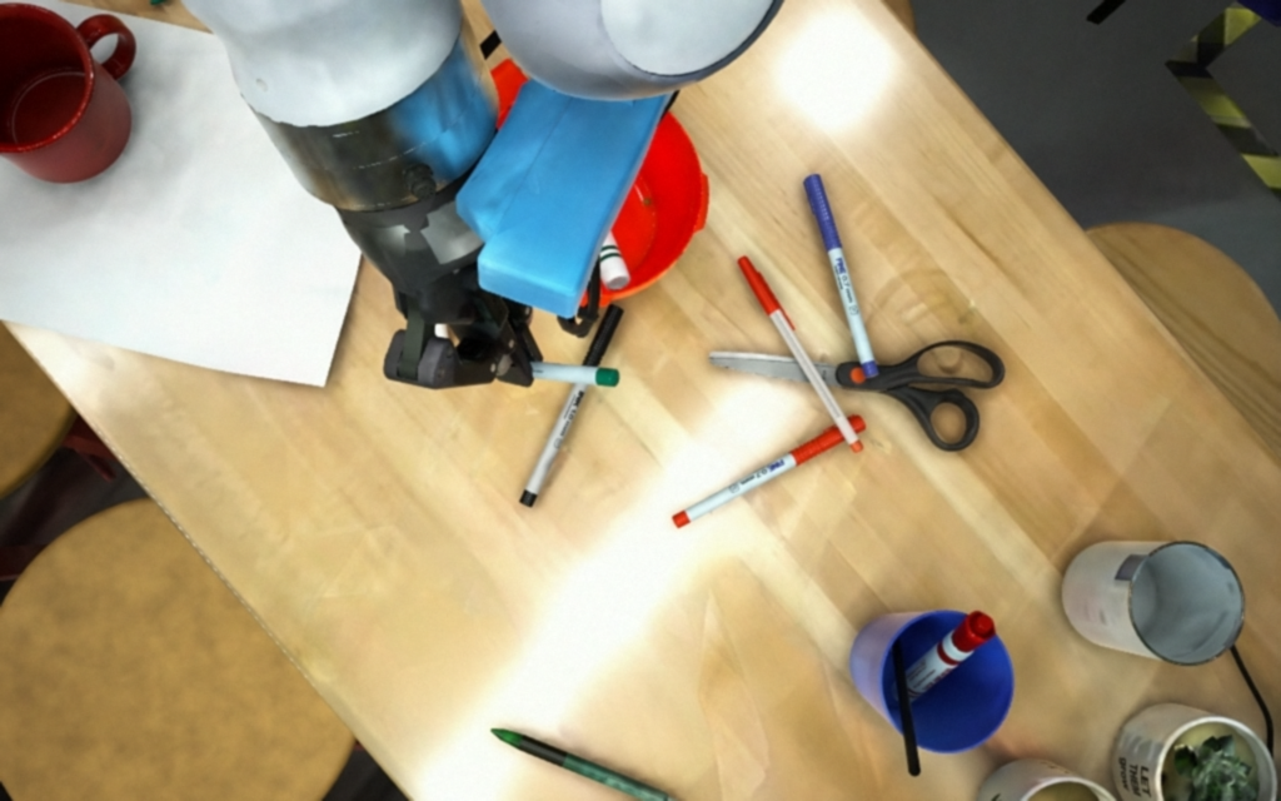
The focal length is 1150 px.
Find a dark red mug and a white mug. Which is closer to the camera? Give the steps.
Dark red mug: at (75, 118), depth ~ 65.7 cm
White mug: at (1199, 603), depth ~ 73.1 cm
Comparison: 65.7 < 73.1
Closer to the camera: dark red mug
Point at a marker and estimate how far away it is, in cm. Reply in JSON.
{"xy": [561, 369], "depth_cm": 59.0}
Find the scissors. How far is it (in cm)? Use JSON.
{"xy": [841, 376], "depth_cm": 76.1}
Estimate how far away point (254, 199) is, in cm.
74.4
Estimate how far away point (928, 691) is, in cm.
75.5
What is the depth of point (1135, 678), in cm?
77.7
